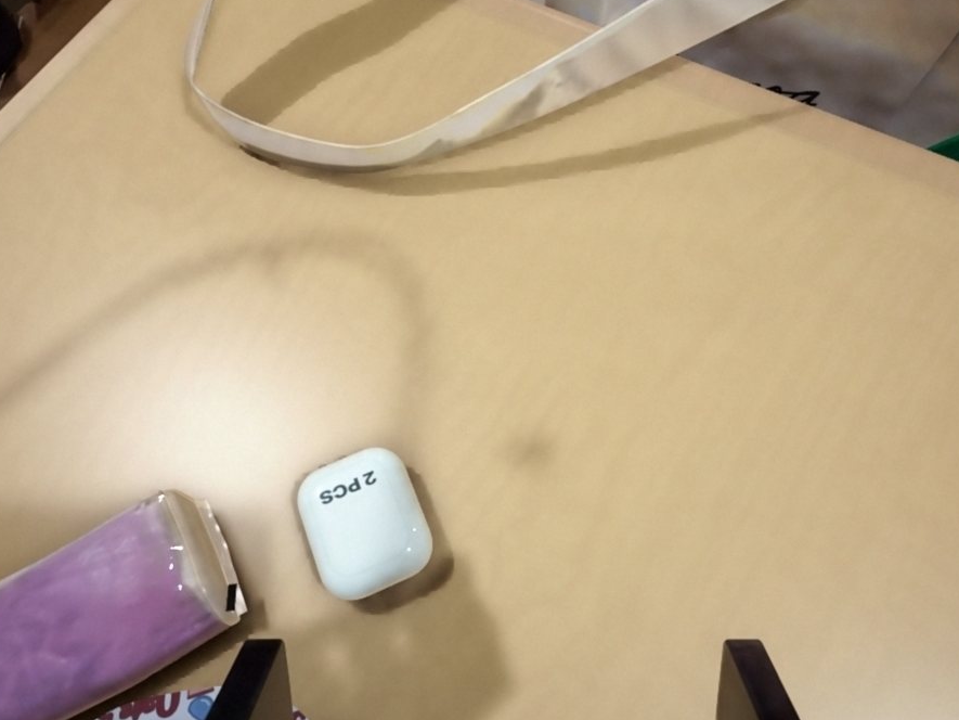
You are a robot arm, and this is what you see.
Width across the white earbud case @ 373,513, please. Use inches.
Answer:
I'd put it at 1.7 inches.
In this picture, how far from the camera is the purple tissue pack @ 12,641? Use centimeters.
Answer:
It's about 27.2 centimeters away.
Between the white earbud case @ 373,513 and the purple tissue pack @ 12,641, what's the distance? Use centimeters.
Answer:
Close to 13.7 centimeters.
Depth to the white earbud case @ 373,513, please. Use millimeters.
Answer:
It's 281 millimeters away.
